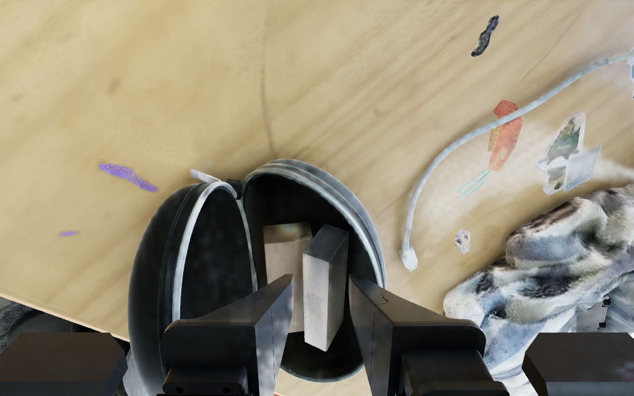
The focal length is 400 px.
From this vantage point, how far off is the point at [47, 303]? 20.0 cm from the camera.
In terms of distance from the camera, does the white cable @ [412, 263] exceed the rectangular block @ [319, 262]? Yes.
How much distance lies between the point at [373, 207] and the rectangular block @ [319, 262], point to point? ~6.3 cm
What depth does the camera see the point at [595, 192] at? The point at [595, 192] sits about 31.3 cm away.
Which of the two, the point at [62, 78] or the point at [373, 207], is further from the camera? The point at [373, 207] is further away.
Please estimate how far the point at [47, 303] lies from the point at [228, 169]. Roughly 11.3 cm in a straight line.
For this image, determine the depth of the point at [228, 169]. 19.1 cm.
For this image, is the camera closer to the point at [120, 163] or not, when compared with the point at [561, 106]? Yes.
